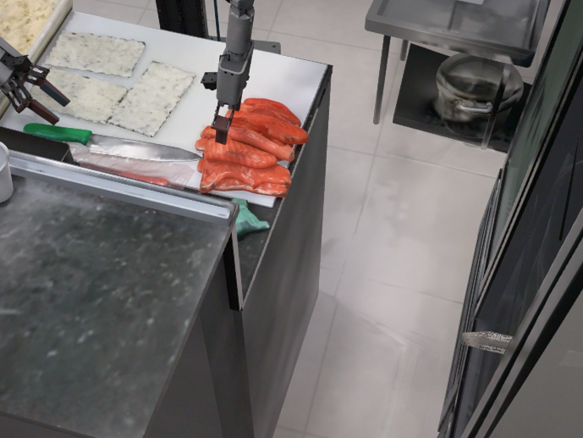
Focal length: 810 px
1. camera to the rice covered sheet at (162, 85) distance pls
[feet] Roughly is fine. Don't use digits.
Six feet
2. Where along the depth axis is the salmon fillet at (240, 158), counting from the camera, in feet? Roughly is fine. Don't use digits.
Five feet
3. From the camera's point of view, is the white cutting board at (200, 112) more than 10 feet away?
No
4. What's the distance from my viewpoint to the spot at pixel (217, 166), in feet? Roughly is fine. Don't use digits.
Five feet
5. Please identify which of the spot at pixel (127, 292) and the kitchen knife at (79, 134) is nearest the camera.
The spot at pixel (127, 292)
